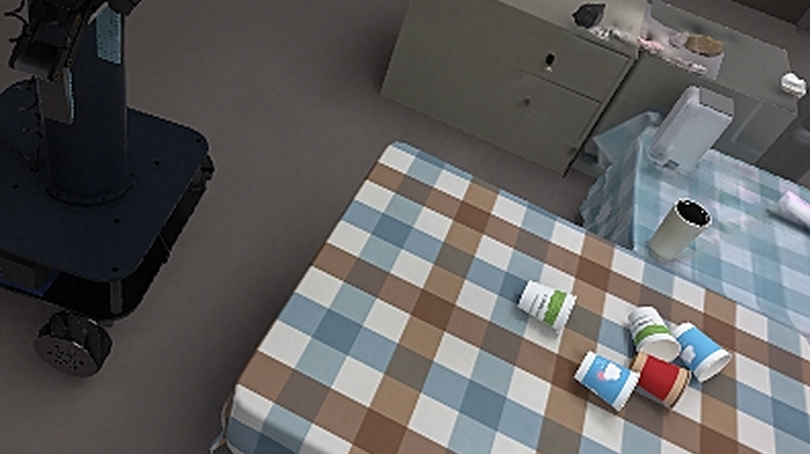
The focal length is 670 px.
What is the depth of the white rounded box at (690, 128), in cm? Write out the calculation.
Real size ≈ 20.9 cm
Edges: (662, 163), (718, 94)
Apparent size = √((718 - 662)² + (163 - 94)²) = 89 px
Depth = focal length × real size / apparent size = 670 × 20.9 / 89 = 157.3 cm
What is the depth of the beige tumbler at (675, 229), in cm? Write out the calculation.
Real size ≈ 14.4 cm
Edges: (652, 253), (701, 204)
Apparent size = √((701 - 652)² + (253 - 204)²) = 69 px
Depth = focal length × real size / apparent size = 670 × 14.4 / 69 = 139.8 cm
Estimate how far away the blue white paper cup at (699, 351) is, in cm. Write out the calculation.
Real size ≈ 10.5 cm
Edges: (677, 329), (719, 371)
Apparent size = √((719 - 677)² + (371 - 329)²) = 59 px
Depth = focal length × real size / apparent size = 670 × 10.5 / 59 = 119.2 cm
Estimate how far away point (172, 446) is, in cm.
134.6
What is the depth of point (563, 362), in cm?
114.4
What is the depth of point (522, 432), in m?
1.04
